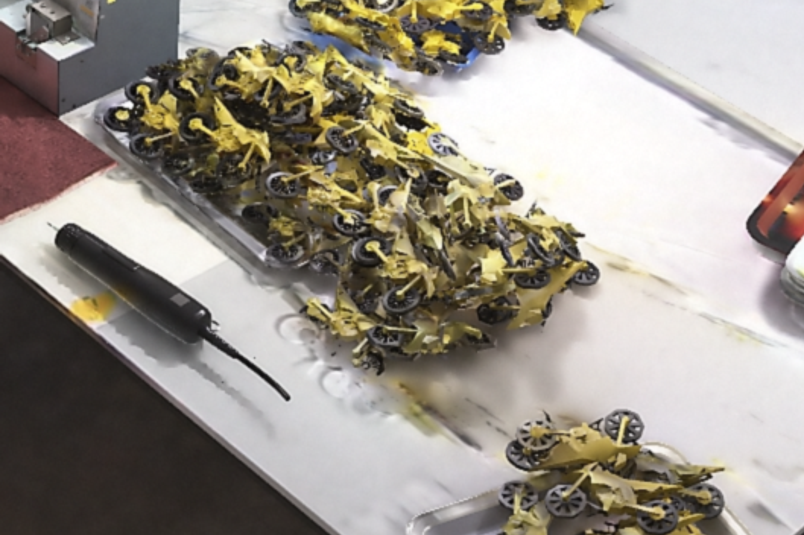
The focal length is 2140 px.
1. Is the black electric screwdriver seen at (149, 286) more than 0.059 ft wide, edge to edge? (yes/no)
Yes.
